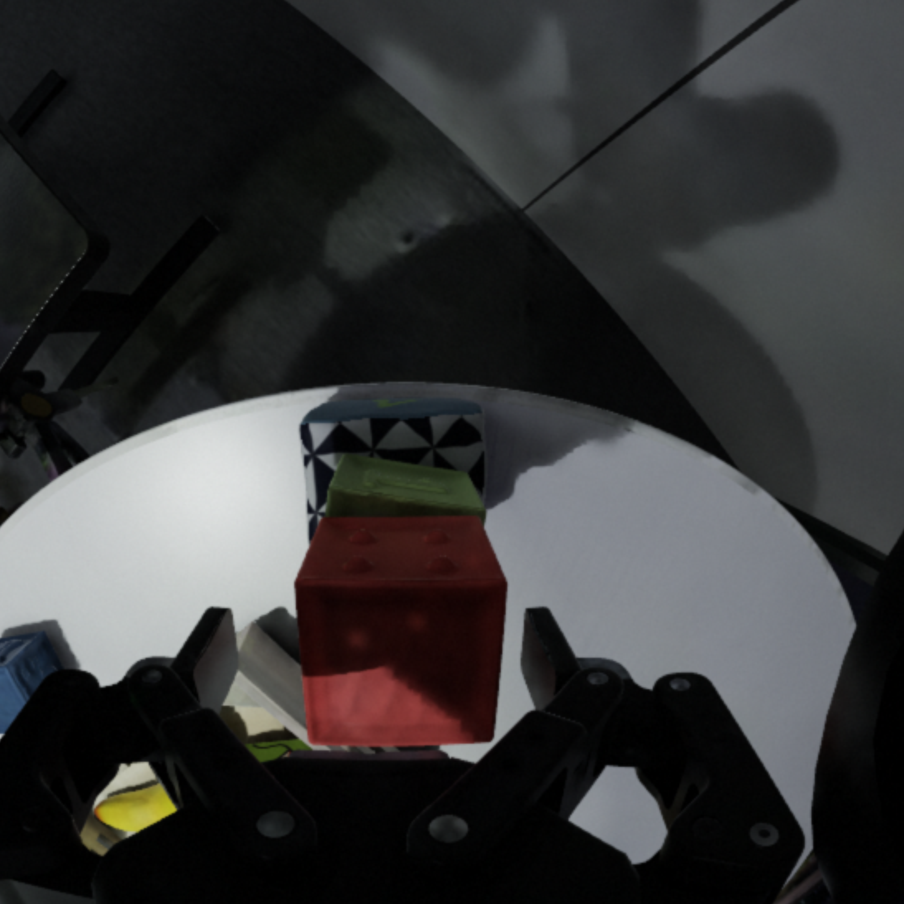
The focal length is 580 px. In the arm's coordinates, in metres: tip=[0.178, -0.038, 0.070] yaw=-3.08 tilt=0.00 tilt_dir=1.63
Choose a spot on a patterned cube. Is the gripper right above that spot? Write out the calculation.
Patterned cube: at (387, 433)
Where the gripper would land: (379, 585)
Gap right in the image ~ 0.003 m
Gap up in the image ~ 0.044 m
Image right, in the arm's axes = (cos(yaw), sin(yaw)) = (cos(-3.08), sin(-3.08)) = (-0.998, -0.062)
Image up, in the arm's axes = (-sin(yaw), cos(yaw)) = (0.062, -0.998)
Move = gap right * image right + gap up * image up = 0.003 * (-0.998, -0.062) + 0.044 * (0.062, -0.998) = (0.000, -0.044) m
Target = tip + move = (0.178, -0.038) + (0.000, -0.044) = (0.178, -0.082) m
Length of the move = sqrt(0.000**2 + (-0.044)**2) = 0.044 m
Lined up (within 0.02 m)? 0.044 >= 0.02, so no
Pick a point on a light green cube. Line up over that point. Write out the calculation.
Light green cube: at (349, 493)
Where the gripper would land: (379, 585)
Gap right in the image ~ -0.010 m
Gap up in the image ~ 0.034 m
Image right, in the arm's axes = (cos(yaw), sin(yaw)) = (cos(-3.08), sin(-3.08)) = (-0.998, -0.062)
Image up, in the arm's axes = (-sin(yaw), cos(yaw)) = (0.062, -0.998)
Move = gap right * image right + gap up * image up = -0.010 * (-0.998, -0.062) + 0.034 * (0.062, -0.998) = (0.012, -0.033) m
Target = tip + move = (0.178, -0.038) + (0.012, -0.033) = (0.190, -0.071) m
Length of the move = sqrt(0.012**2 + (-0.033)**2) = 0.035 m
Lined up before moving (within 0.02 m)? 0.035 >= 0.02, so no
